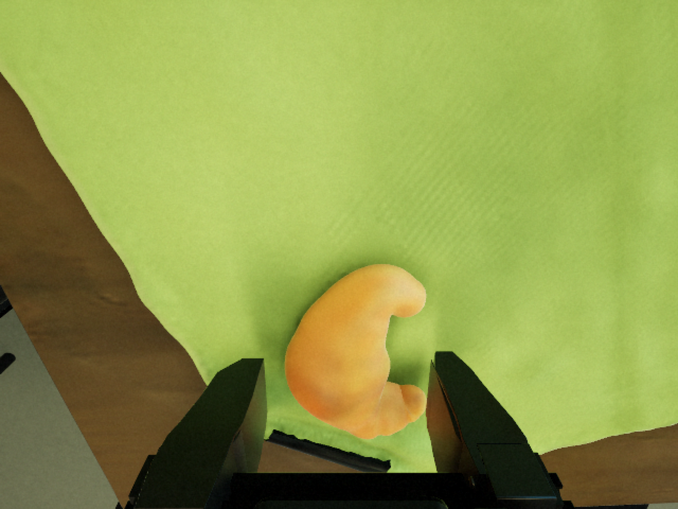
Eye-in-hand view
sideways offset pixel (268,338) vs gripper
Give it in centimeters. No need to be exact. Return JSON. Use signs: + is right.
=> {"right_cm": -3}
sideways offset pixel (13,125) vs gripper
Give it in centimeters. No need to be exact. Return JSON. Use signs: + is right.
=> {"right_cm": -9}
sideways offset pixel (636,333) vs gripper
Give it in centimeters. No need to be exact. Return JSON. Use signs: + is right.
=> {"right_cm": 11}
